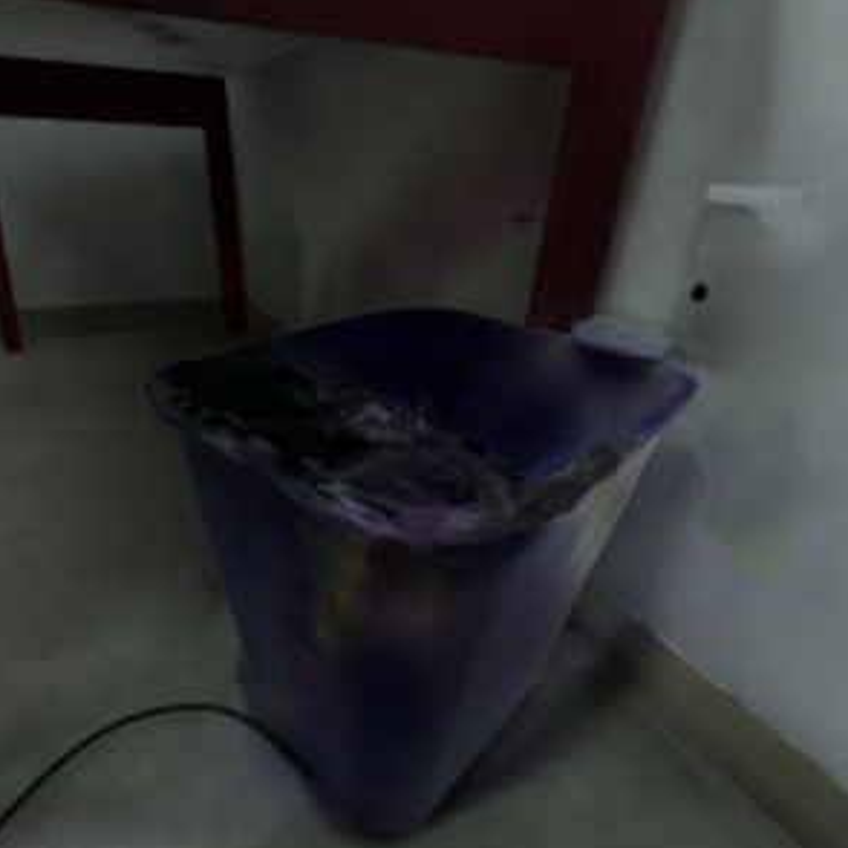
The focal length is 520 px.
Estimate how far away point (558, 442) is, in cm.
54.7
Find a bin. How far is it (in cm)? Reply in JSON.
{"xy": [408, 572], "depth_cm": 26.0}
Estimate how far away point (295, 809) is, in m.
0.505
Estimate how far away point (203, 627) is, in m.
0.696
